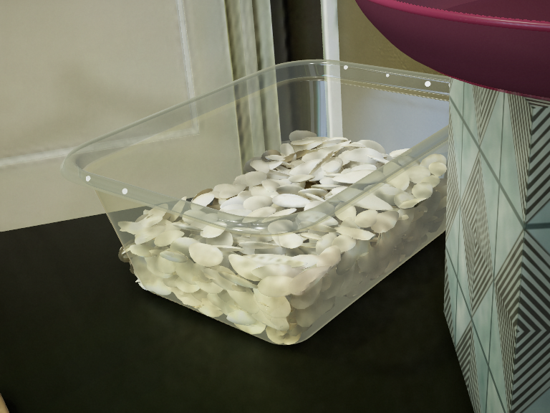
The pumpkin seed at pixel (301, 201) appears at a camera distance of 373 mm.
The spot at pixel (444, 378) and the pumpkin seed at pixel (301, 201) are 108 mm apart.
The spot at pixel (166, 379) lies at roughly 318 mm from the camera.
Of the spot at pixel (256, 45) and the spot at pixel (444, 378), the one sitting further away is the spot at pixel (256, 45).
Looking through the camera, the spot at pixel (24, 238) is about 443 mm away.
